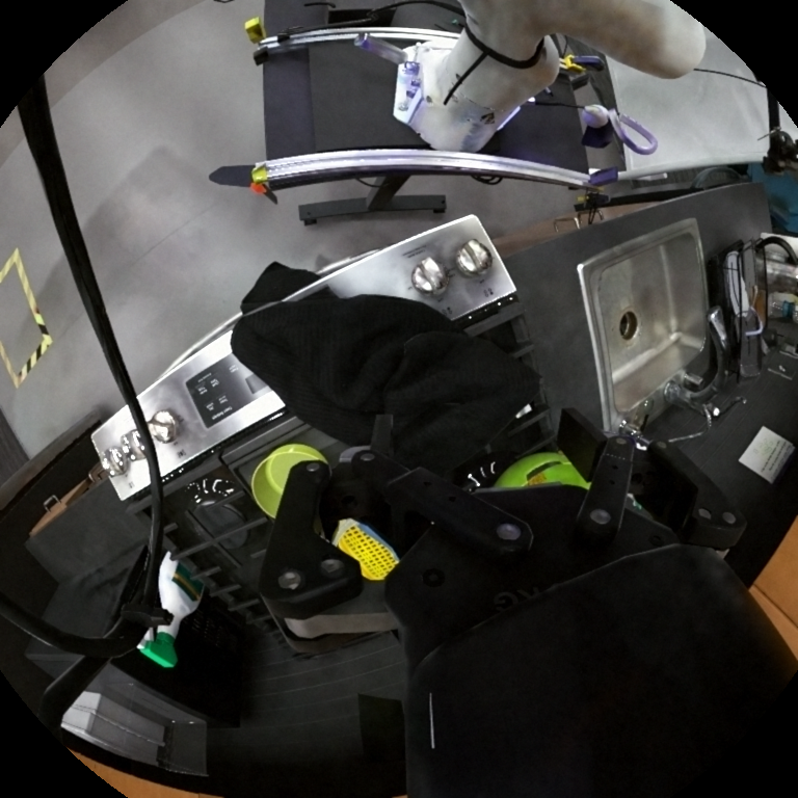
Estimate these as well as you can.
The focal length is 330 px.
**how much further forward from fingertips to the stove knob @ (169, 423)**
Approximately 21.3 cm.

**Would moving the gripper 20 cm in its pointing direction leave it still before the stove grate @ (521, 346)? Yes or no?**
Yes.

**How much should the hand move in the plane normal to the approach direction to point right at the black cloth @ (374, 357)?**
7.0 cm to the left / 2.8 cm down.

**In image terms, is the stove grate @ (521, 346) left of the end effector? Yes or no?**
No.

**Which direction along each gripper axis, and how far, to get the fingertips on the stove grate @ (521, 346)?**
14.2 cm to the right / 2.7 cm down / 31.1 cm forward.

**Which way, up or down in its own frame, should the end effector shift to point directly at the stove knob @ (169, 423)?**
Down.

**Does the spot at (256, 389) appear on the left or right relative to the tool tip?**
Left.

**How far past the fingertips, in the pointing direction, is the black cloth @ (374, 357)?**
Approximately 23.7 cm.

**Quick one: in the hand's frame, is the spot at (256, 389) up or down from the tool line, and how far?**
7.4 cm down.

